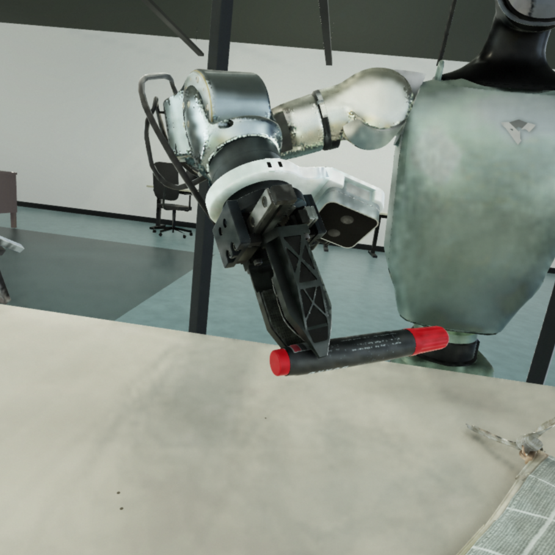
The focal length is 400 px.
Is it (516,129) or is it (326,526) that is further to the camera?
(516,129)

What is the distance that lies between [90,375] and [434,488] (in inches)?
10.47

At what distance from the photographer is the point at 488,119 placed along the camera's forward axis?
42.2cm

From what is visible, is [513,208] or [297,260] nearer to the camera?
[297,260]

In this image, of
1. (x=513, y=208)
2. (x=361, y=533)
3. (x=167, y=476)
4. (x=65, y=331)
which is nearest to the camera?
(x=361, y=533)

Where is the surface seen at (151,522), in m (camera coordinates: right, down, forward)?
(-0.062, 0.121, 0.194)

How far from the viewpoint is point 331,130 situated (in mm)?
459

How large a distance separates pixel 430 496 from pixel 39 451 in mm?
233

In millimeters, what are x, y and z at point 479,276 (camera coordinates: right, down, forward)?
(239, -1, 484)

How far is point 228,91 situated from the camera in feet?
0.841

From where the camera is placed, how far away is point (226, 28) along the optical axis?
3.341ft

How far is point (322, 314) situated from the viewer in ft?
0.747

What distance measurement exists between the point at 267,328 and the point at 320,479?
9.5 cm

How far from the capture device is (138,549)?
0.589 feet

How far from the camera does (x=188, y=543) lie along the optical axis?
0.609ft

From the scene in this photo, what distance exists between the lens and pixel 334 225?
0.286 meters

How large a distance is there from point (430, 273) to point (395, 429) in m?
0.245
